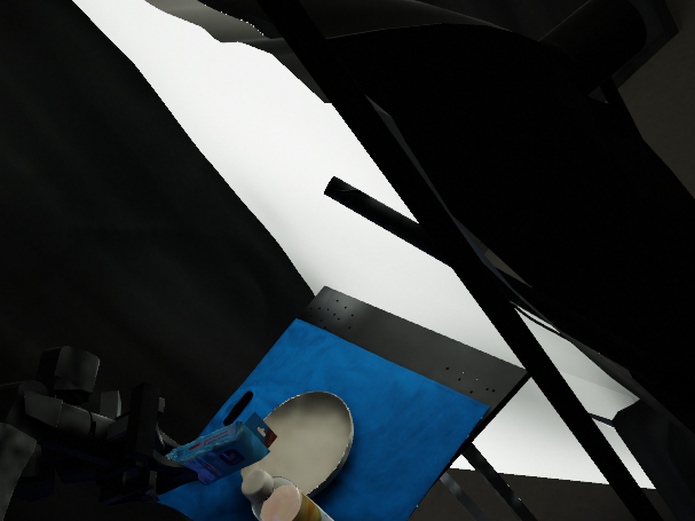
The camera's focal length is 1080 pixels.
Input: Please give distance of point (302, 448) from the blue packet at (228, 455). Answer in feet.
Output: 0.4
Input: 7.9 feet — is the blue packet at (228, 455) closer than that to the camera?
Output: yes
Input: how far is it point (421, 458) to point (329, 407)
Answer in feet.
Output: 0.7
